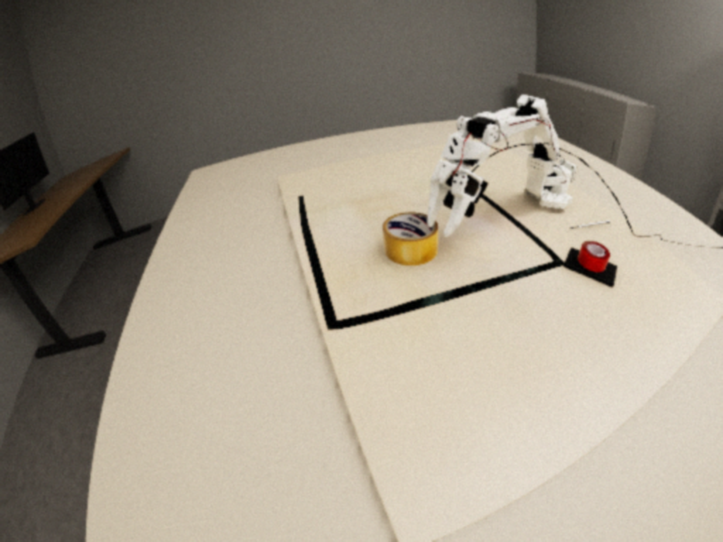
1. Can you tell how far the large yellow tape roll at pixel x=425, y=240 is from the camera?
501 millimetres
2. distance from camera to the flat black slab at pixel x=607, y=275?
444 millimetres
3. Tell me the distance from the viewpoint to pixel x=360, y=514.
260 millimetres
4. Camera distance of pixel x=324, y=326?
444 millimetres
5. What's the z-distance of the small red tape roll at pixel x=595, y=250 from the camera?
470 millimetres
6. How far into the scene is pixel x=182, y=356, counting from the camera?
433 millimetres
